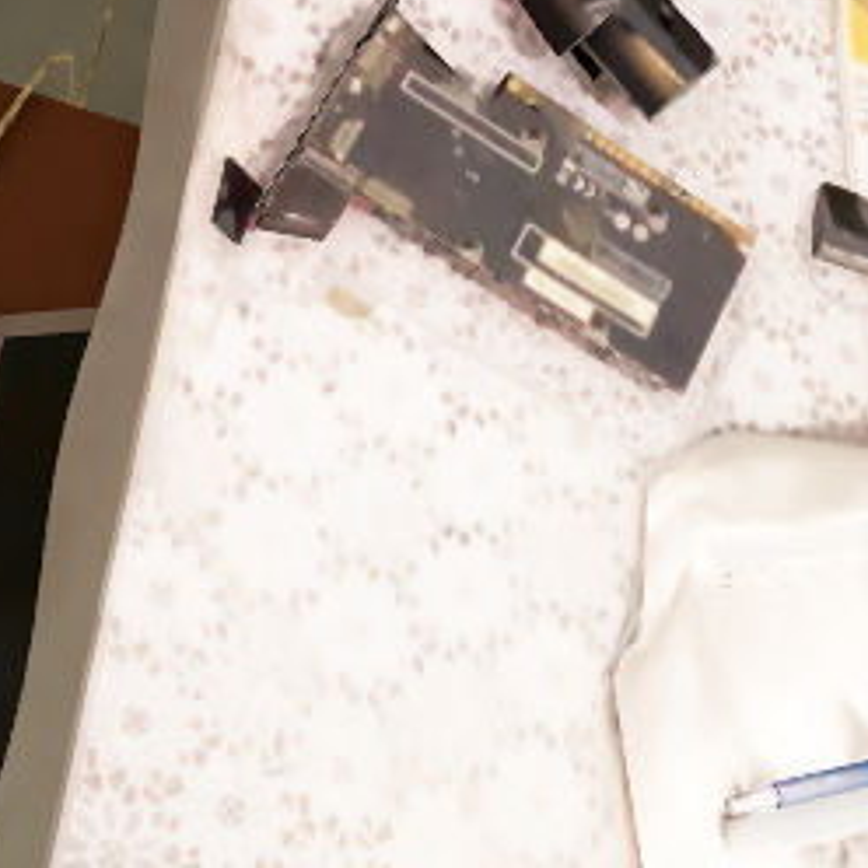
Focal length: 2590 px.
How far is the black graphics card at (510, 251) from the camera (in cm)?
85.4
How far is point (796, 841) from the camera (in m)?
0.81
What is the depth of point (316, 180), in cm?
83.7
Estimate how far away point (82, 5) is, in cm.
171.4
